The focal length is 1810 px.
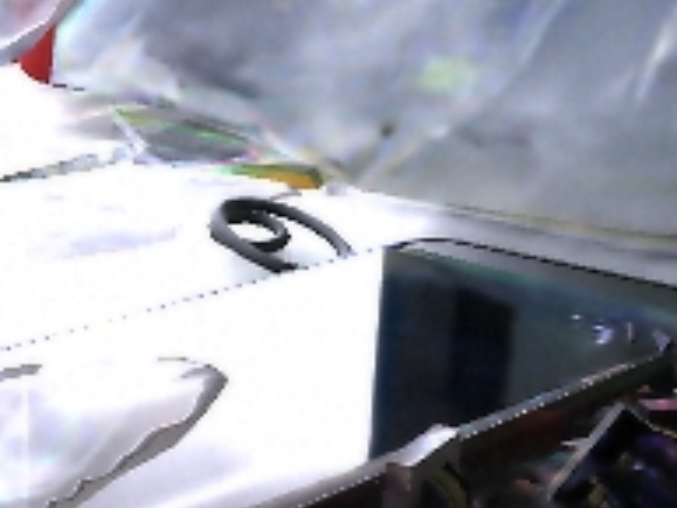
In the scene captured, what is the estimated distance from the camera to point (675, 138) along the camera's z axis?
1.322 ft

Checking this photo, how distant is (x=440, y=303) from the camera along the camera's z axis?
1.038ft

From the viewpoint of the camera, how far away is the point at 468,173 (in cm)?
44.1

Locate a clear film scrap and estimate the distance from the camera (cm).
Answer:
(40,450), 22.4 cm

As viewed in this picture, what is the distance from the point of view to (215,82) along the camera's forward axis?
48.5cm

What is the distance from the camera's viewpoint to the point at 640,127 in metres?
0.409

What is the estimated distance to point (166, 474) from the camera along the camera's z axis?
9.20 inches

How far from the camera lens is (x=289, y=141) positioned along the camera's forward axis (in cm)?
48.3

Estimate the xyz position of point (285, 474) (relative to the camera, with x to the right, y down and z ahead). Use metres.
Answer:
(-0.007, 0.029, 0.236)

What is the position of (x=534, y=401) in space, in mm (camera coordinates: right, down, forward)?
(29, 22, 271)

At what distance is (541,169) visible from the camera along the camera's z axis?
419 mm
